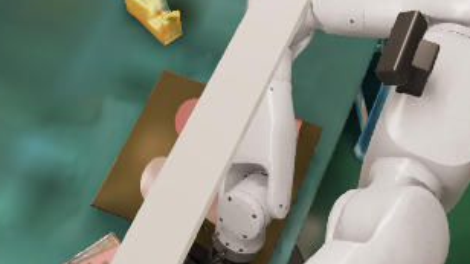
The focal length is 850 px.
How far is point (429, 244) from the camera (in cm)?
103.2
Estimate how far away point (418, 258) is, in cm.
101.8
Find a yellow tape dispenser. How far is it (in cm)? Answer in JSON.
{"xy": [151, 2], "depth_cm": 185.6}
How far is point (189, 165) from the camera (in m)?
0.663
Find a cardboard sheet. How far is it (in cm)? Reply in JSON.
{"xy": [151, 127], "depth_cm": 167.3}
